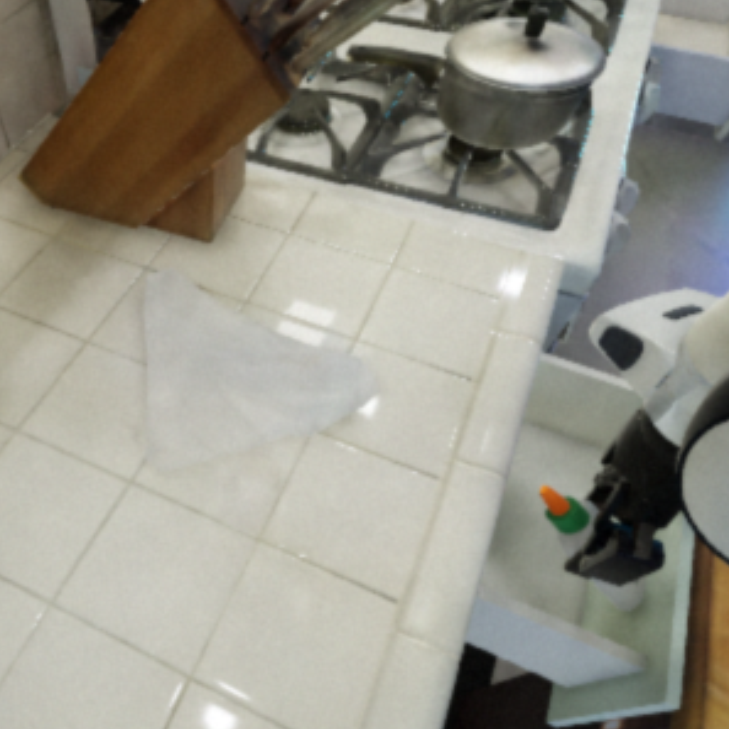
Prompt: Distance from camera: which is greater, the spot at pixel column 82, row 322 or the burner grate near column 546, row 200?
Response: the burner grate near column 546, row 200

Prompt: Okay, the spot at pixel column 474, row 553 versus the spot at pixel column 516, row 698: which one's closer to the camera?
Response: the spot at pixel column 474, row 553

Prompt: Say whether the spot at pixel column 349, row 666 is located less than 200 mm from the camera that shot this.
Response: no

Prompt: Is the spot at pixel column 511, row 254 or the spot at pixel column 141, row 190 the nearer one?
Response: the spot at pixel column 141, row 190

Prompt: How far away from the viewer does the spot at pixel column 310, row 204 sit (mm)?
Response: approx. 649 mm

